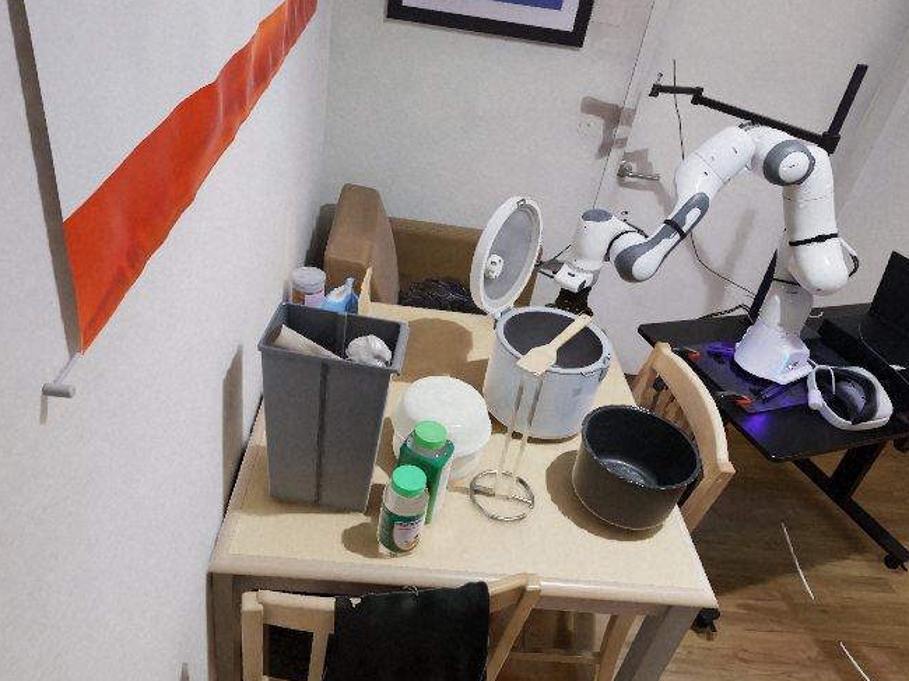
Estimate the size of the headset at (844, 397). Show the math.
Physical size: about 20.9 cm
Opposite edges: (808, 396), (890, 400)
Size in pixels = sqrt((890 - 808)^2 + (400 - 396)^2) = 82 px
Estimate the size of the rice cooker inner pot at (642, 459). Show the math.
Physical size: about 20.9 cm
Opposite edges: (580, 441), (682, 492)
Size in pixels = sqrt((682 - 580)^2 + (492 - 441)^2) = 114 px
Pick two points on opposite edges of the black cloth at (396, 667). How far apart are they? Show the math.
Physical size: about 25.3 cm
Opposite edges: (325, 667), (486, 667)
Size in pixels = 486 - 325 = 161 px
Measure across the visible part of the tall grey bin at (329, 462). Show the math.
Physical size: about 37.2 cm
Opposite edges: (304, 503), (338, 310)
Size in pixels = sqrt((338 - 304)^2 + (503 - 310)^2) = 196 px
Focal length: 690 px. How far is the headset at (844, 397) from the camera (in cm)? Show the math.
Depth = focal length * physical size / size in pixels = 690 * 20.9 / 82 = 175.9 cm
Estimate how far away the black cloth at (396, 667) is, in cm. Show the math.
Depth = focal length * physical size / size in pixels = 690 * 25.3 / 161 = 108.4 cm
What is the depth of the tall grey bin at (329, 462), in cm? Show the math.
Depth = focal length * physical size / size in pixels = 690 * 37.2 / 196 = 131.0 cm
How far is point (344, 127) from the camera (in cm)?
244.2
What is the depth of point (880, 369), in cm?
201.0
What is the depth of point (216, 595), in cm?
122.4
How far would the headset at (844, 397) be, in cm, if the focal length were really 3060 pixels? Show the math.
Depth = focal length * physical size / size in pixels = 3060 * 20.9 / 82 = 779.9 cm
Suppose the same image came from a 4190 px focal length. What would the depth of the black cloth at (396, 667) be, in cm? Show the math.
Depth = focal length * physical size / size in pixels = 4190 * 25.3 / 161 = 658.4 cm
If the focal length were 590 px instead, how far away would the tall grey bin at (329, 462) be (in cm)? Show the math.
Depth = focal length * physical size / size in pixels = 590 * 37.2 / 196 = 112.0 cm
